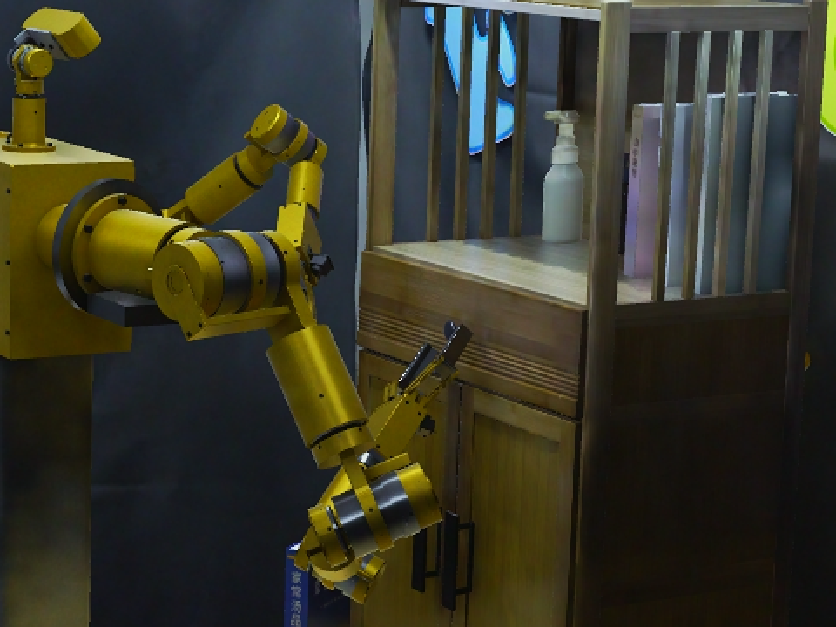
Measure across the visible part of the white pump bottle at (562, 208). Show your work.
Real span ≈ 11.7 cm
Edges: (561, 243), (564, 163)
Span in pixels = √((564 - 561)² + (243 - 163)²) = 80 px
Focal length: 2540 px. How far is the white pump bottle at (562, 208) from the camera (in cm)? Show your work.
Depth = focal length × real span / span in pixels = 2540 × 11.7 / 80 = 371.5 cm
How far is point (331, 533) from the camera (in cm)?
296.3
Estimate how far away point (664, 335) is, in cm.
327.0
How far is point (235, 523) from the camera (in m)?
4.367
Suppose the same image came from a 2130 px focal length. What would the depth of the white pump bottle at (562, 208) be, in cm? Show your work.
Depth = focal length × real span / span in pixels = 2130 × 11.7 / 80 = 311.5 cm
